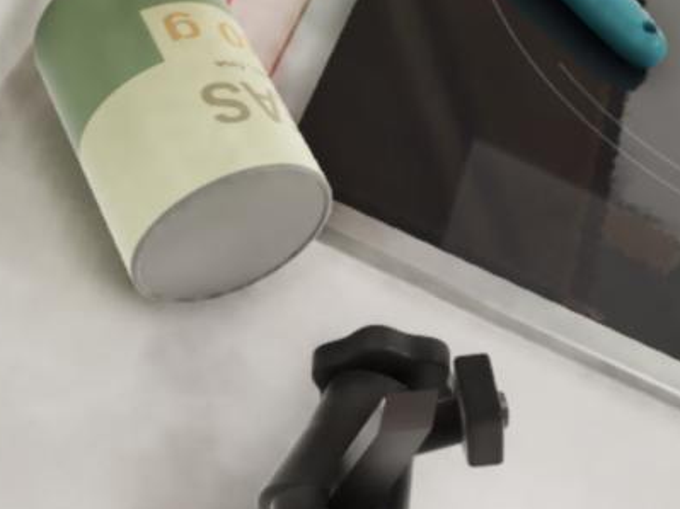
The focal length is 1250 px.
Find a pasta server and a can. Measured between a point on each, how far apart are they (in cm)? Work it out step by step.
Pasta server: at (634, 36), depth ~ 33.1 cm
Can: at (171, 208), depth ~ 22.3 cm
Gap in the image plane ~ 13.2 cm
Depth gap = 33.1 - 22.3 = 10.8 cm
Total distance = sqrt(gap in the image plane**2 + depth gap**2) = sqrt(13.2**2 + 10.8**2) = 17.1 cm
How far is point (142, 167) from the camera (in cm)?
22.9
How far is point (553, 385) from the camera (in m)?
0.268
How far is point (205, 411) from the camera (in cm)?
24.0
